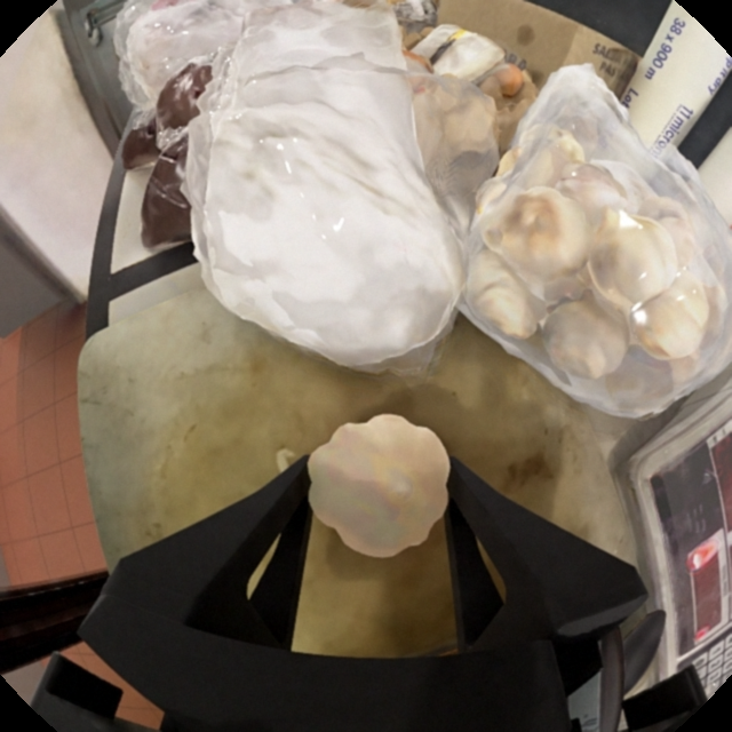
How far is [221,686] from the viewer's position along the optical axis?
0.025 metres

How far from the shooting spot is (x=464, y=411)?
164mm

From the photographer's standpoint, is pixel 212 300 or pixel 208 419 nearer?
pixel 208 419

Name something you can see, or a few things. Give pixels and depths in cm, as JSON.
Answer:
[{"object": "white garlic bulb", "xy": [389, 506], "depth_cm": 8.0}]

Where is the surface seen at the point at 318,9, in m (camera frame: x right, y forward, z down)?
(-0.022, 0.089, -0.169)

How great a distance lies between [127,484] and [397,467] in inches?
6.00

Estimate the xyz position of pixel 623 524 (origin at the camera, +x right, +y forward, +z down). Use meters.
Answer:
(0.159, 0.143, 0.098)

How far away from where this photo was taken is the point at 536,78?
0.229 m

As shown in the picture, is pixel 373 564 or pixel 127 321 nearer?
pixel 373 564

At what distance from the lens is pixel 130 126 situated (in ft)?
0.999

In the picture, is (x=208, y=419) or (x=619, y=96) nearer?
(x=208, y=419)

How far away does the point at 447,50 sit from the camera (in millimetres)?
200

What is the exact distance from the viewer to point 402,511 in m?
0.081

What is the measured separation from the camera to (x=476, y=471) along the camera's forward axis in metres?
0.153

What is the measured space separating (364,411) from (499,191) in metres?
0.134

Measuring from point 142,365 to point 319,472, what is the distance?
0.141 metres

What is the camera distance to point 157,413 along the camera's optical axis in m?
0.154

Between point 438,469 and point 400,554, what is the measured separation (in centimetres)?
7.5
